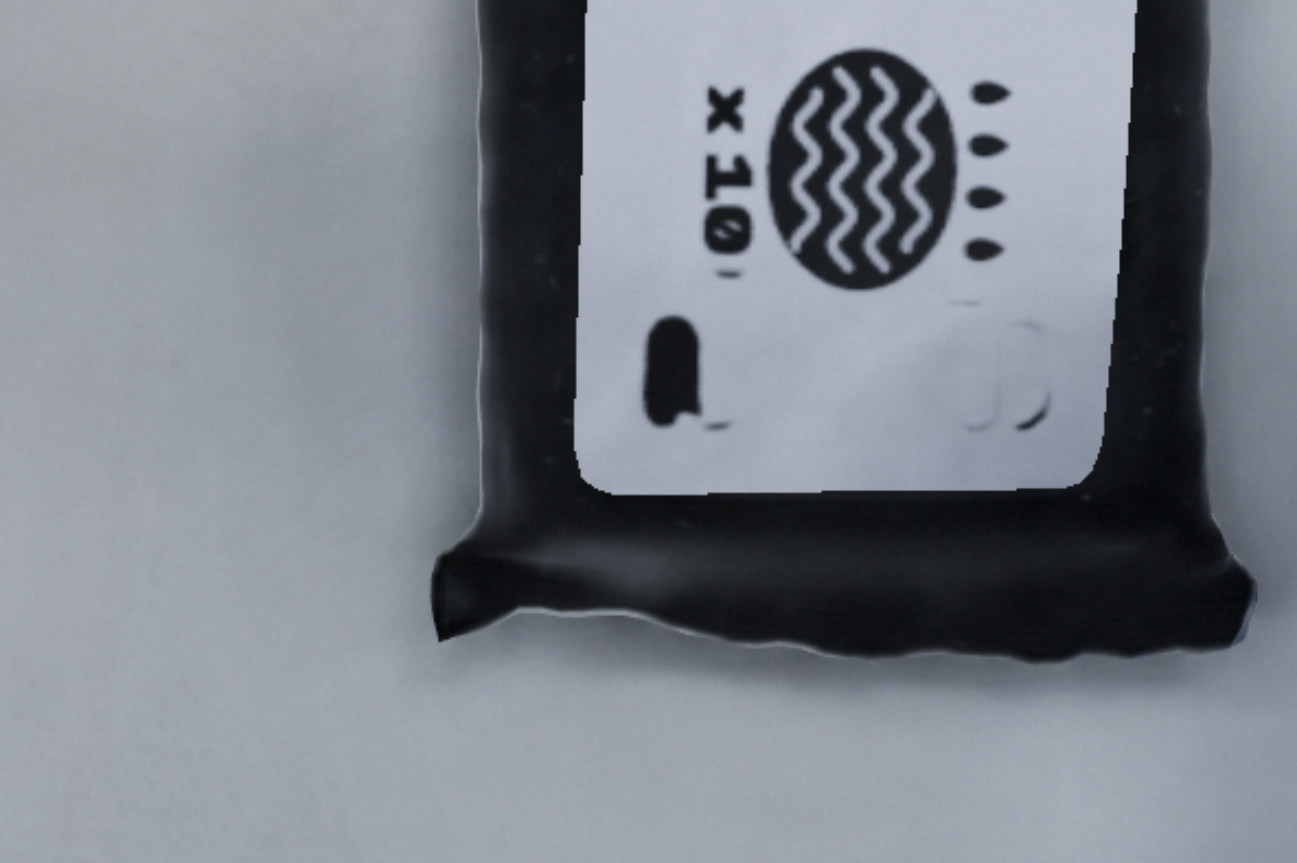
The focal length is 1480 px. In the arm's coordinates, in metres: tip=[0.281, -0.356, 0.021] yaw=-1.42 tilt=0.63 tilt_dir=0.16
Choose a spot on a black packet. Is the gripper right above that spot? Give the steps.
Black packet: pixel (976, 349)
Where the gripper would land: (859, 512)
Offset right in the picture ~ 0.012 m
Offset up in the picture ~ 0.016 m
Picture right, in the arm's axes = (cos(yaw), sin(yaw)) = (cos(-1.42), sin(-1.42)) = (0.150, -0.989)
Picture up, in the arm's axes = (-sin(yaw), cos(yaw)) = (0.989, 0.150)
Move = offset right * picture right + offset up * picture up = 0.012 * (0.150, -0.989) + 0.016 * (0.989, 0.150) = (0.018, -0.009) m
Goal = tip + move = (0.281, -0.356) + (0.018, -0.009) = (0.299, -0.365) m
Distance to move = sqrt(0.018**2 + (-0.009)**2) = 0.02012 m
Lined up (within 0.02 m)? 0.02012 >= 0.02, so no
